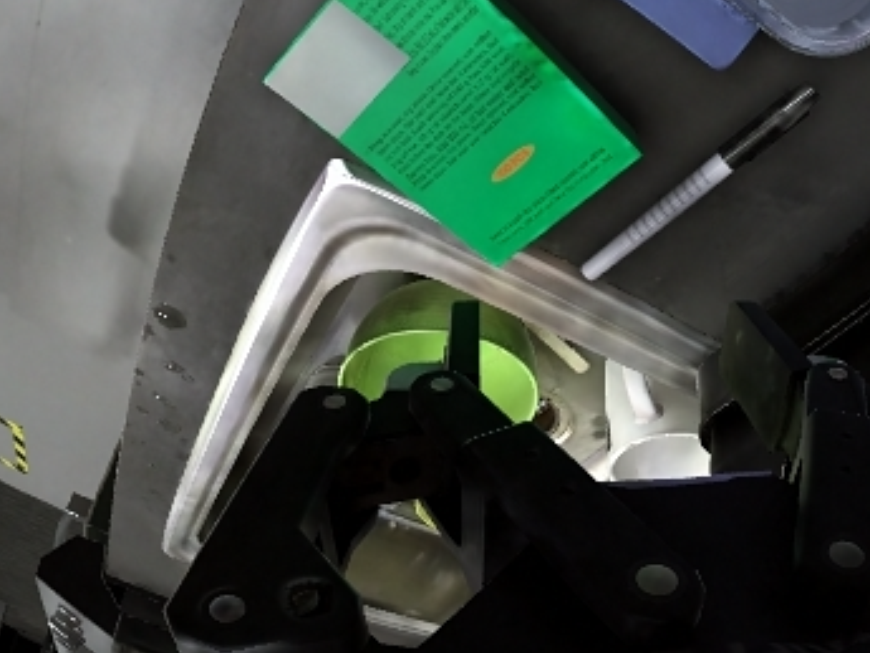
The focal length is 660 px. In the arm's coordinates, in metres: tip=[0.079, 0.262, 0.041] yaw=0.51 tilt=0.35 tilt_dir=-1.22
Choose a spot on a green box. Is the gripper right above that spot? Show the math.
Green box: at (445, 134)
Spot straight below the gripper: (577, 130)
Error right in the image ≈ -0.051 m
Error up in the image ≈ -0.003 m
Image right, in the arm's axes = (cos(yaw), sin(yaw)) = (cos(0.51), sin(0.51)) = (0.873, 0.488)
Image up, in the arm's axes = (-sin(yaw), cos(yaw)) = (-0.488, 0.873)
Move = error right × image right + error up × image up = -0.051 × (0.873, 0.488) + (-0.003) × (-0.488, 0.873) = (-0.043, -0.028) m
Target = tip + move = (0.079, 0.262) + (-0.043, -0.028) = (0.036, 0.234) m
Length of the move = √((-0.043)² + (-0.028)²) = 0.051 m
Lined up (within 0.02 m)? 0.051 ≥ 0.02, so no
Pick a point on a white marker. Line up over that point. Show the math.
White marker: at (667, 210)
Spot straight below the gripper: (577, 130)
Error right in the image ≈ 0.044 m
Error up in the image ≈ -0.043 m
Image right, in the arm's axes = (cos(yaw), sin(yaw)) = (cos(0.51), sin(0.51)) = (0.873, 0.488)
Image up, in the arm's axes = (-sin(yaw), cos(yaw)) = (-0.488, 0.873)
Move = error right × image right + error up × image up = 0.044 × (0.873, 0.488) + (-0.043) × (-0.488, 0.873) = (0.059, -0.016) m
Target = tip + move = (0.079, 0.262) + (0.059, -0.016) = (0.138, 0.246) m
Length of the move = √(0.059² + (-0.016)²) = 0.061 m
Lined up already (within 0.02 m)? 0.061 ≥ 0.02, so no
